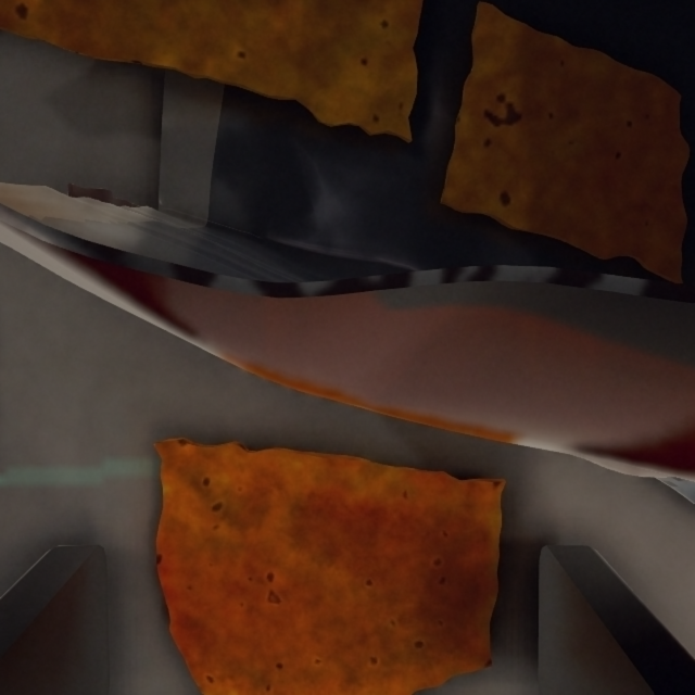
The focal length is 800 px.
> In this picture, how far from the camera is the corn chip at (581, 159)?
~9.1cm
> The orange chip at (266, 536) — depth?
~10.0cm
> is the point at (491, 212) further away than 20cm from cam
no
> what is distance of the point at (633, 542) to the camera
~10.3cm
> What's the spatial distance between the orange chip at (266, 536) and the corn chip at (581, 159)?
~5.9cm
